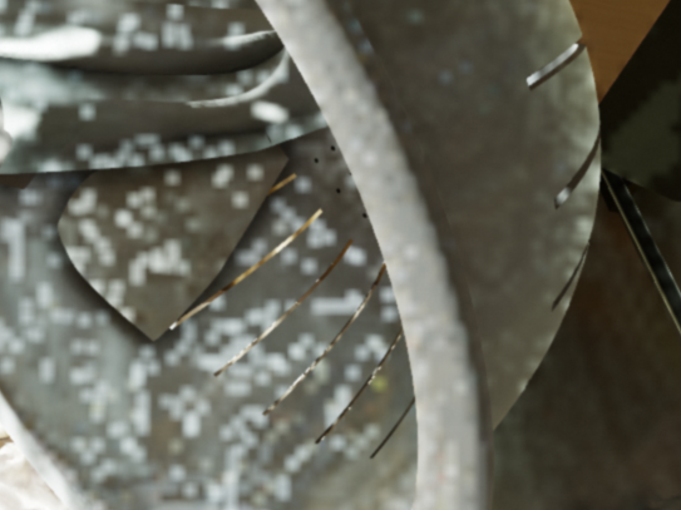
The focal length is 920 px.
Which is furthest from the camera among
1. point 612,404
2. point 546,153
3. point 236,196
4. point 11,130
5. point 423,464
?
point 612,404

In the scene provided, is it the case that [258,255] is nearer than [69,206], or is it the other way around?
[69,206]

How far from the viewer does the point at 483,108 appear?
189 mm

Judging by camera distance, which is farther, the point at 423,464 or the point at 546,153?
the point at 546,153

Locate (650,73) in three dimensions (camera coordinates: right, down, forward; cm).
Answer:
(25.5, -15.0, 75.4)

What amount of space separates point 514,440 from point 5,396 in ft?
2.83

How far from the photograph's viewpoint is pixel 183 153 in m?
0.35

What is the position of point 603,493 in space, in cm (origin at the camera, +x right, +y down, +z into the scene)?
(32.2, 29.1, 110.4)

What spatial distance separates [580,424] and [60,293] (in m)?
0.94

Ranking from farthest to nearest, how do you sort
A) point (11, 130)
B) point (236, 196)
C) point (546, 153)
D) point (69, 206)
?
1. point (236, 196)
2. point (69, 206)
3. point (11, 130)
4. point (546, 153)

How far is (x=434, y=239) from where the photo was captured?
0.14m

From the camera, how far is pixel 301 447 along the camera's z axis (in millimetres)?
327

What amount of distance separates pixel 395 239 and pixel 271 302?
229 mm

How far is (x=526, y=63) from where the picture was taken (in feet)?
0.66

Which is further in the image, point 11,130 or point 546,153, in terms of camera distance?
point 11,130

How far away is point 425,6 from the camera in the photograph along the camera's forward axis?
18.4cm

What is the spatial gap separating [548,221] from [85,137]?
190mm

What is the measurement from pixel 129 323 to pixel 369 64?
0.24 m

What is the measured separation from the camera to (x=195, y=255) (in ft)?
1.19

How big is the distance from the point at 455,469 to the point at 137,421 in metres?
0.20

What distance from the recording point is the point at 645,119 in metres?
0.80

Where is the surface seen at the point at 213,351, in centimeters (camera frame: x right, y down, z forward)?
(-5.0, 3.8, 36.4)

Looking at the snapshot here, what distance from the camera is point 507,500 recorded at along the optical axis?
1.05 meters
